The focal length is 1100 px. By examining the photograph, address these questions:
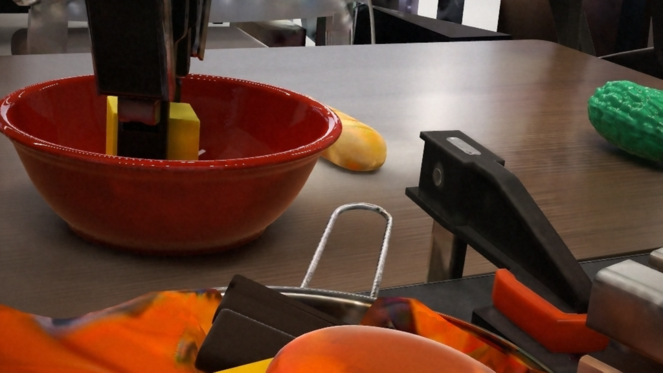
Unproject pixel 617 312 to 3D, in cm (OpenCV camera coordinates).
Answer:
(6.9, 3.1, 26.6)

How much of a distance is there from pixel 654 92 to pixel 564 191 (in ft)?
0.365

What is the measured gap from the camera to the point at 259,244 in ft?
1.656

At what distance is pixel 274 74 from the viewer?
82.3 cm

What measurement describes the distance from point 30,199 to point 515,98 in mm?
401

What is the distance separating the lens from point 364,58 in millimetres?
898

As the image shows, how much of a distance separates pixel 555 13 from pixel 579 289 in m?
0.770

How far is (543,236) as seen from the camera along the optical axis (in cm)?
33.3

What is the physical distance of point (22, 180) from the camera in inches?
22.11

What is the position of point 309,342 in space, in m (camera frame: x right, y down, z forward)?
(-0.005, 0.032, 0.225)

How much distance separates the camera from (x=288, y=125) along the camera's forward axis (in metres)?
0.555

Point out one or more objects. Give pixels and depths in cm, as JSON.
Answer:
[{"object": "metal strainer", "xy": [348, 313], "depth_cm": 30.2}, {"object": "black clamp", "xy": [450, 175], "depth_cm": 37.2}, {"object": "red bowl", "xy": [285, 138], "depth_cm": 55.5}]

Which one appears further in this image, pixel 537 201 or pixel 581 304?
pixel 537 201

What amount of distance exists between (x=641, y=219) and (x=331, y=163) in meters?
0.174

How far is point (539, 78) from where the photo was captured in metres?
0.878

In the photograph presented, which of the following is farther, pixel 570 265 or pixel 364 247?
pixel 364 247

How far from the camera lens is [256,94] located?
0.571 meters

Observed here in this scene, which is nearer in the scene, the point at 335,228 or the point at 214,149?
the point at 335,228
